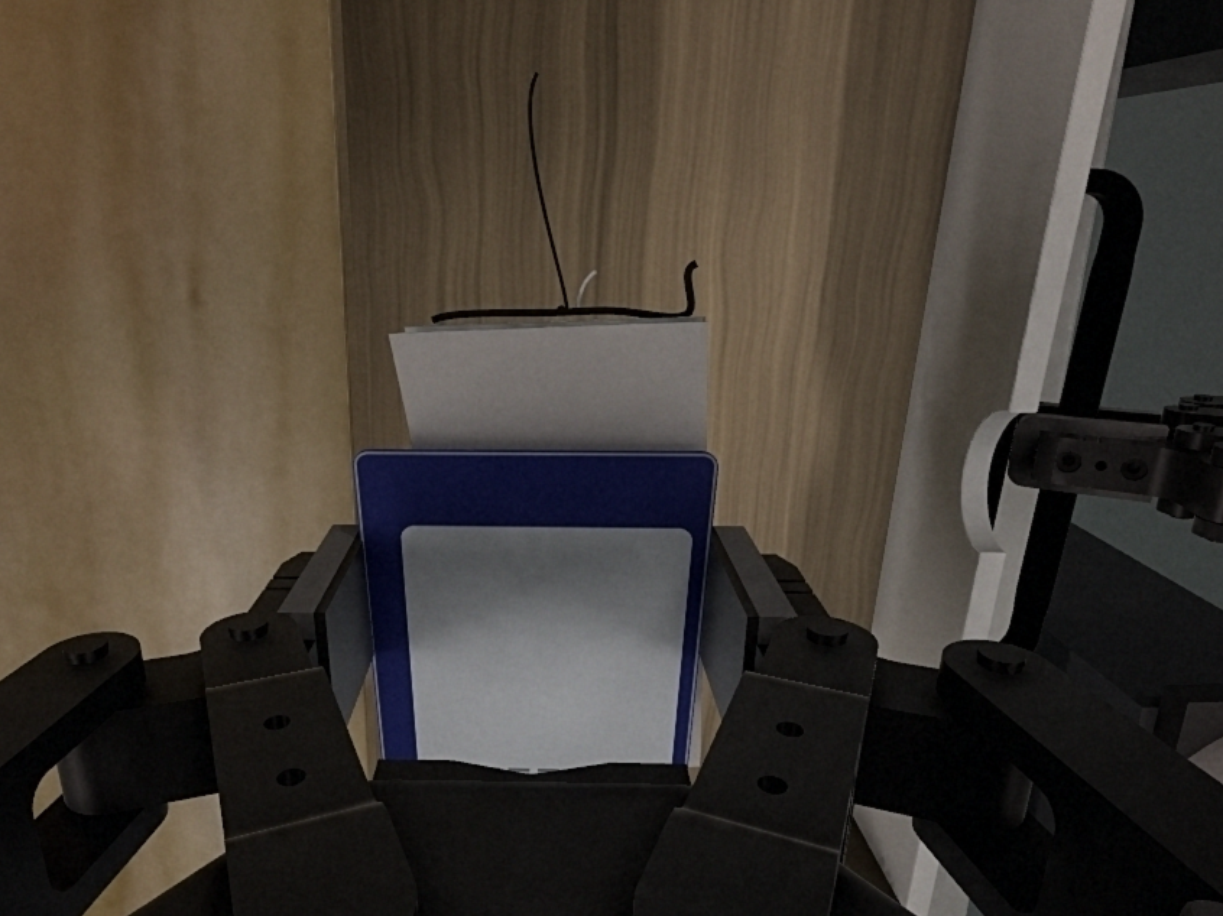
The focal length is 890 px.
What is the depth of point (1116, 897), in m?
0.080
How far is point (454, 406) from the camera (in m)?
0.139
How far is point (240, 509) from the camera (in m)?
0.227
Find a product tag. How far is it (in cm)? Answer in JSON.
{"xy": [473, 528], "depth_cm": 14.2}
